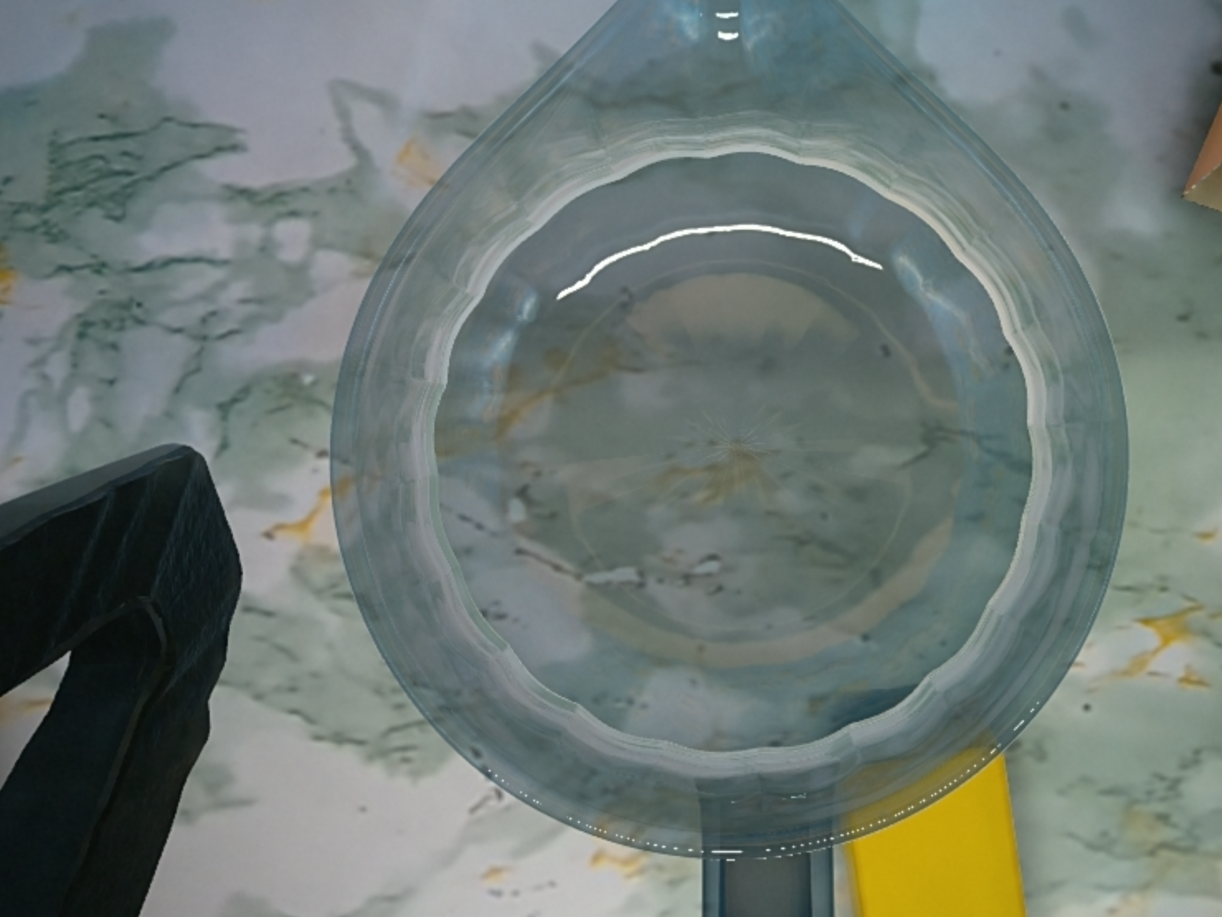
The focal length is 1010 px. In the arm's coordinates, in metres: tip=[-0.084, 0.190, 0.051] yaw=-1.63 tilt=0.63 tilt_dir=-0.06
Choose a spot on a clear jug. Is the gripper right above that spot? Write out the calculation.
Clear jug: at (836, 337)
Going straight down, the gripper lands at: (758, 475)
Offset right in the image ≈ 0.015 m
Offset up in the image ≈ 0.025 m
Image right, in the arm's axes = (cos(yaw), sin(yaw)) = (cos(-1.63), sin(-1.63)) = (-0.059, -0.998)
Image up, in the arm's axes = (-sin(yaw), cos(yaw)) = (0.998, -0.059)
Move = offset right × image right + offset up × image up = 0.015 × (-0.059, -0.998) + 0.025 × (0.998, -0.059) = (0.024, -0.016) m
Target = tip + move = (-0.084, 0.190) + (0.024, -0.016) = (-0.060, 0.174) m
Distance to move = √(0.024² + (-0.016)²) = 0.029 m
Lined up (within 0.02 m)? 0.029 ≥ 0.02, so no
